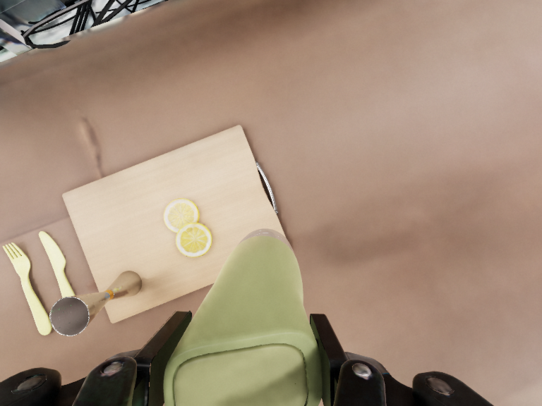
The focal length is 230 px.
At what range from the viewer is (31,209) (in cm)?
40.0

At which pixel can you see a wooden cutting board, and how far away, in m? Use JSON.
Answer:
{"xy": [121, 220], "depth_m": 0.388}

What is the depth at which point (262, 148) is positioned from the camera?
40.6 cm

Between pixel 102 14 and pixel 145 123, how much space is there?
20.4 centimetres

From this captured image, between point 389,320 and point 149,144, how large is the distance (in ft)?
1.740

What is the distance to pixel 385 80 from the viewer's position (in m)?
0.411

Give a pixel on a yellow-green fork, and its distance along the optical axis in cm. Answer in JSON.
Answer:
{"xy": [37, 312], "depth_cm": 39.0}

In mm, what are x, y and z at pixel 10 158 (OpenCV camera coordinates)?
(-463, -78, 401)

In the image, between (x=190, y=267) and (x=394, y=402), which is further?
(x=190, y=267)

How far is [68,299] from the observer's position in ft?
0.928

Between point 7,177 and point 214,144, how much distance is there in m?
0.373

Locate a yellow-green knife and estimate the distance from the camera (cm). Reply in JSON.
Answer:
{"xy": [65, 287], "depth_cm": 39.2}

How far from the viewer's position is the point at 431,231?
40.6cm

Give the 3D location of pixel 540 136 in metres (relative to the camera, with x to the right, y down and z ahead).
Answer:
(0.490, -0.121, 0.412)

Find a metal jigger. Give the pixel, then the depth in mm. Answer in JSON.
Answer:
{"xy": [70, 321], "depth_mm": 286}

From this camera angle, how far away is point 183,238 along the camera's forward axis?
0.382 m

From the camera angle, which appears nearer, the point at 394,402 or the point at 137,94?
the point at 394,402

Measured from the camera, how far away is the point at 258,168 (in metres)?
0.396

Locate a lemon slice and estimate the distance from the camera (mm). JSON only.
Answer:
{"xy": [187, 208], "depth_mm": 386}

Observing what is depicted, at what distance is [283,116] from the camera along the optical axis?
1.337ft

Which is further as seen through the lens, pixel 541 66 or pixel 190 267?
pixel 541 66

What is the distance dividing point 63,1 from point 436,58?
2.235 feet
